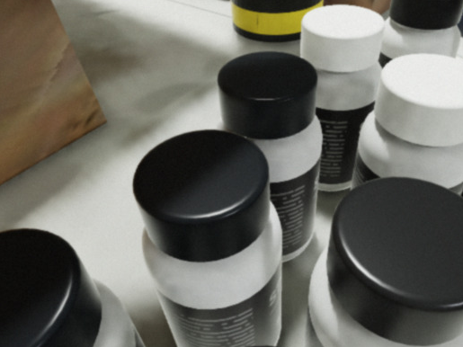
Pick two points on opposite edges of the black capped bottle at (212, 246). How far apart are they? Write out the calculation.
Real size ~ 4.6 cm
Endpoints: (143, 260), (282, 232)
Size in the image = sqrt((282 - 143)**2 + (260 - 232)**2) = 142 px
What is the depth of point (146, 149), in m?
0.283
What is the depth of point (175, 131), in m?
0.298
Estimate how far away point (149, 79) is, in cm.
35.7
